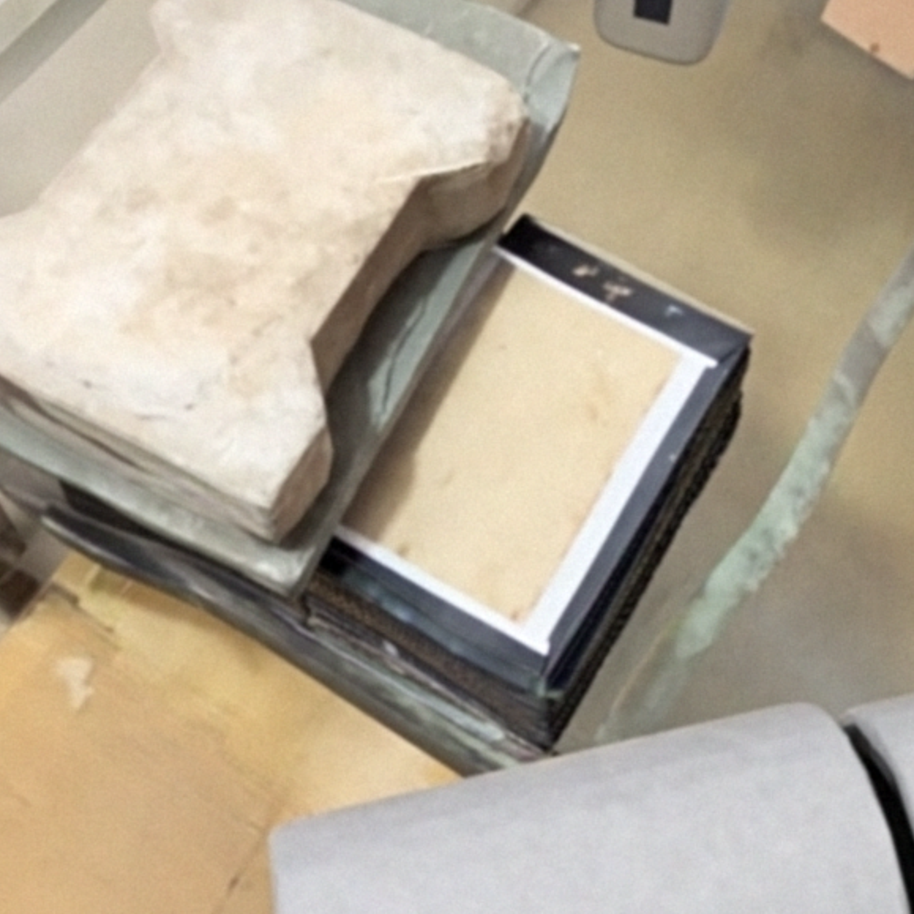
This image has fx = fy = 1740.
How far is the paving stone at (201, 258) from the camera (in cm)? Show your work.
True size ≈ 19.7 cm
Edges: (72, 451), (367, 13)
Size in pixels = √((367 − 72)² + (451 − 13)²) = 528 px
Distance from the camera = focal length × true size ÷ size in pixels = 1740 × 19.7 ÷ 528 = 64.9 cm
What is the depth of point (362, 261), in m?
0.624
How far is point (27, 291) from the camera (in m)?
0.604
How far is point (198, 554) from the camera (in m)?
0.770
